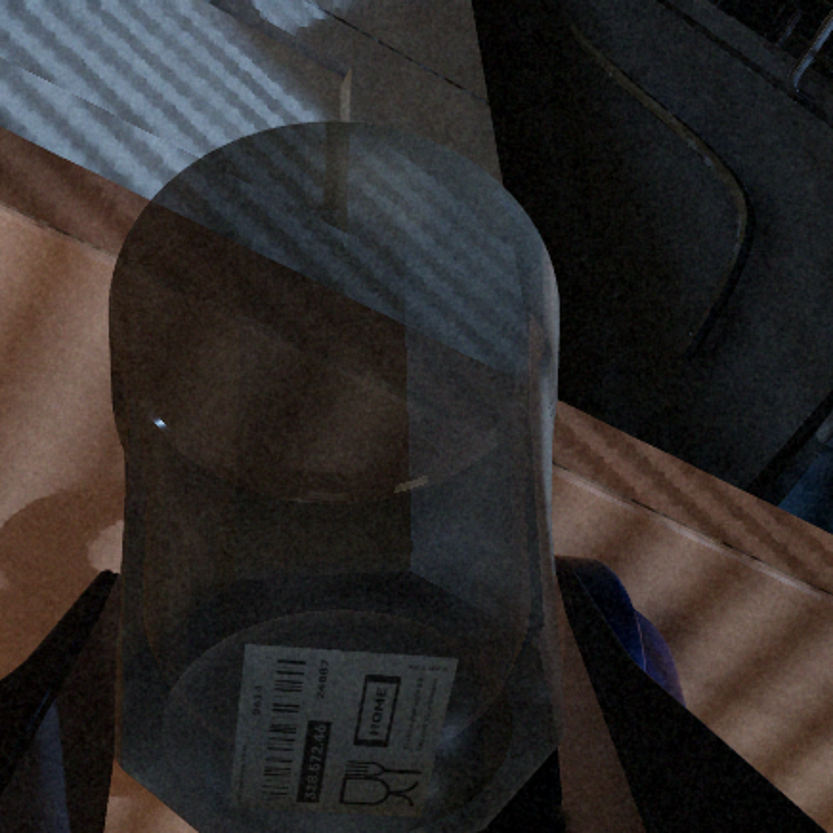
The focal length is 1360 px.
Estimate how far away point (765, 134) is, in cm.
49.4
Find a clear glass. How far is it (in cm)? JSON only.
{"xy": [348, 255], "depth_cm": 21.2}
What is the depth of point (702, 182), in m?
0.52
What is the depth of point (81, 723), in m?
0.18
